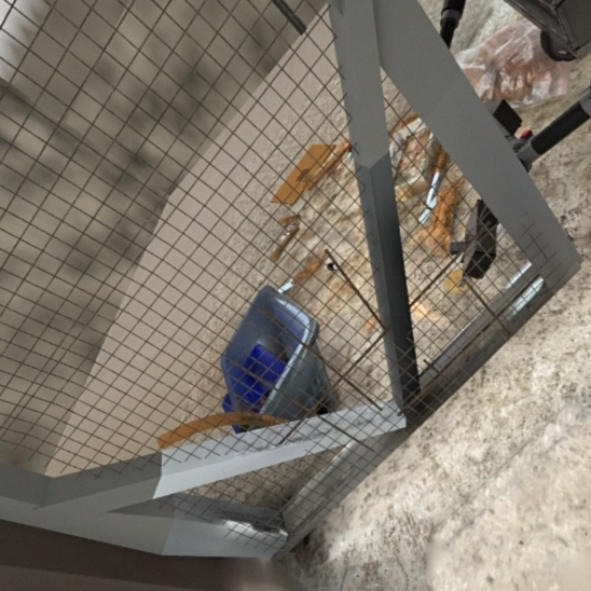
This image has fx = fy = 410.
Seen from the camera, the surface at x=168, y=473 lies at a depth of sixty-five centimetres.
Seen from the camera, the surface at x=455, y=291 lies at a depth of one hundred one centimetres.
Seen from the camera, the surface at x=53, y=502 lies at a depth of sixty-two centimetres.
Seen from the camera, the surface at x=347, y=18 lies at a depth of forty-five centimetres.
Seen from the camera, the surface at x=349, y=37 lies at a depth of forty-five centimetres.
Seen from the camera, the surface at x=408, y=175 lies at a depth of one hundred forty-six centimetres.
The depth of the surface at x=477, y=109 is fifty-three centimetres.
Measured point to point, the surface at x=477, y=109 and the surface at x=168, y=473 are seventy centimetres apart.
